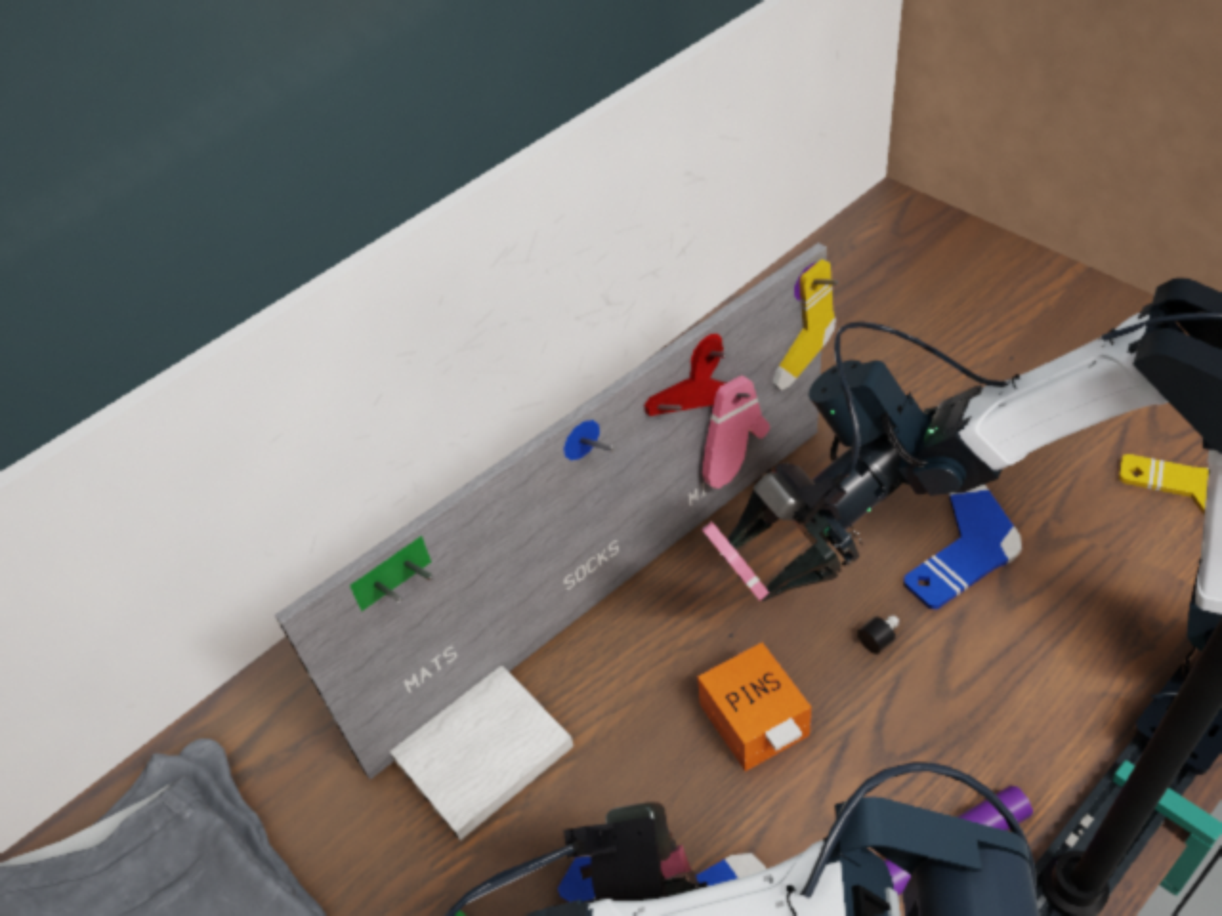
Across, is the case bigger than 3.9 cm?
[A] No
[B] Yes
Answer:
B
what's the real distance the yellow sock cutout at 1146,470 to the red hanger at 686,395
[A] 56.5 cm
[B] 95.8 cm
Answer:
A
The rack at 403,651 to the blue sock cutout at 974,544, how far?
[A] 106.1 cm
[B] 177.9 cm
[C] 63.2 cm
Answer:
C
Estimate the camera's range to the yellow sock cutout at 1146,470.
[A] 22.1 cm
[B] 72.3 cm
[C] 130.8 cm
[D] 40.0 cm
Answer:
C
